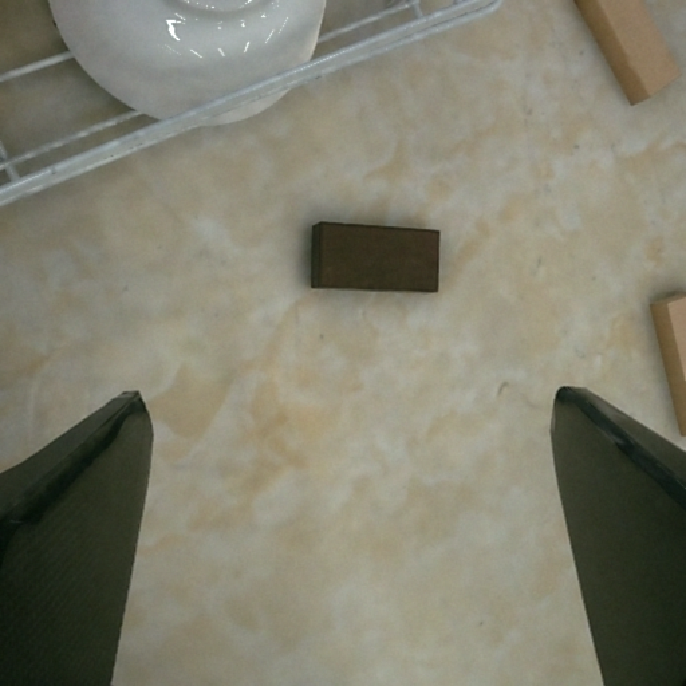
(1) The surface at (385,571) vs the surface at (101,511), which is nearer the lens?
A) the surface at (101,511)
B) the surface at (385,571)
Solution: A)
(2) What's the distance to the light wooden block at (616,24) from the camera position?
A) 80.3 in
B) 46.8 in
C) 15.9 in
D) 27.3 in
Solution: C)
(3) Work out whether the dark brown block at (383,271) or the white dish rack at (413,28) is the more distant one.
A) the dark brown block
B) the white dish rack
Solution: A)
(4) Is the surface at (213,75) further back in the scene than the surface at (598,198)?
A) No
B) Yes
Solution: A)
